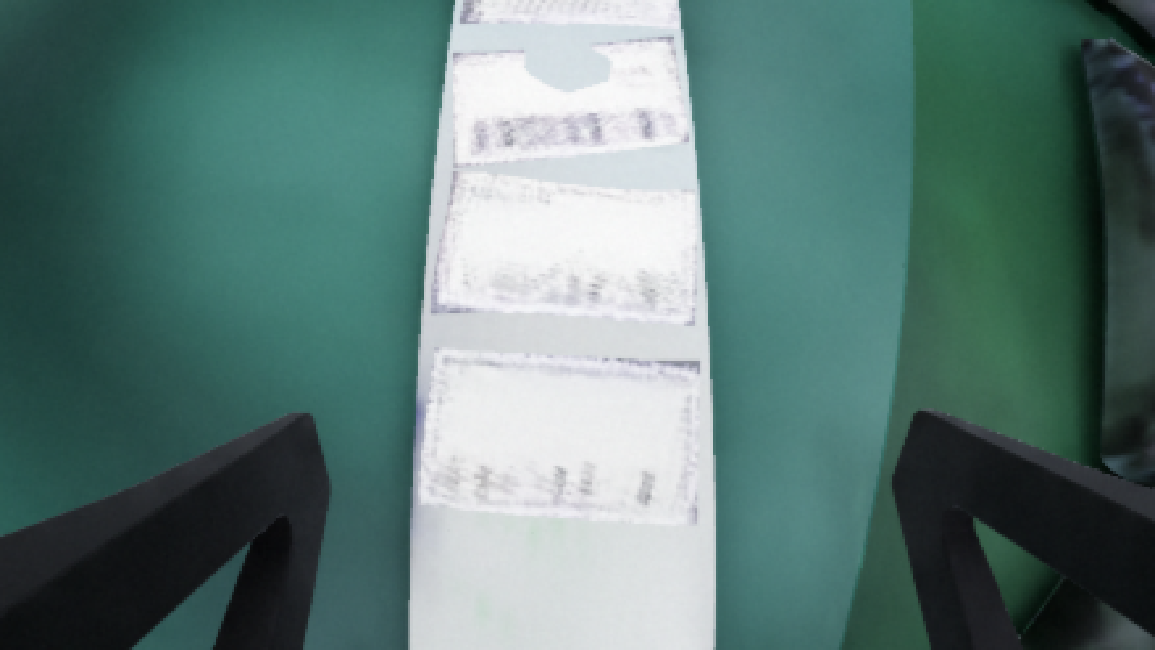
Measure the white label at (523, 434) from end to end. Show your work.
Actual size ~ 5.6 cm
Edge pixels: (423, 429), (696, 443)
Size in pixels = sqrt((696 - 423)**2 + (443 - 429)**2) = 273 px
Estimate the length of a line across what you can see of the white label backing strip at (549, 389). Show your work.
Actual size ~ 6.2 cm
Edge pixels: (418, 389), (710, 389)
Size in pixels = 710 - 418 = 292 px
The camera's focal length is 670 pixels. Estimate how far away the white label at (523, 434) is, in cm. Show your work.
Distance = focal length * actual size / size in pixels = 670 * 5.6 / 273 = 13.7 cm
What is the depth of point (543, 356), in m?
0.139
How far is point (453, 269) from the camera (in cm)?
14.3
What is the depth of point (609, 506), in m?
0.132
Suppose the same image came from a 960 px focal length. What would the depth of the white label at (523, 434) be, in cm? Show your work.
Distance = focal length * actual size / size in pixels = 960 * 5.6 / 273 = 19.7 cm
